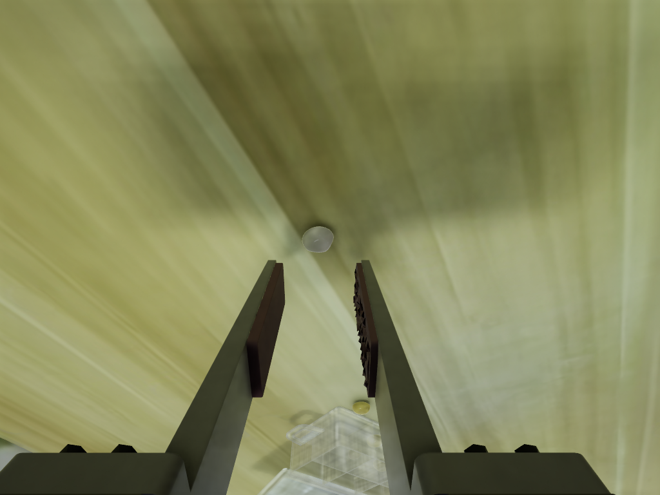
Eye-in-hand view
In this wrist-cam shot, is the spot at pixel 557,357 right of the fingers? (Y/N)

Y

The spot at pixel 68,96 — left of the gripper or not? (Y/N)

Y

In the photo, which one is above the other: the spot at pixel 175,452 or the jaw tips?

The jaw tips

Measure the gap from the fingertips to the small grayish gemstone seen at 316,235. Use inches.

0.9 inches

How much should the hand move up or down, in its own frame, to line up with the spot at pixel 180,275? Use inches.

Down: 0.5 inches

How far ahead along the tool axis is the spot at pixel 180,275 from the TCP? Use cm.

3.5 centimeters

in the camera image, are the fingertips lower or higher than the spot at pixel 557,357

Higher

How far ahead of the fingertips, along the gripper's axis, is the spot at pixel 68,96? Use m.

0.012 meters

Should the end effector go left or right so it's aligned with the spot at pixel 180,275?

Left

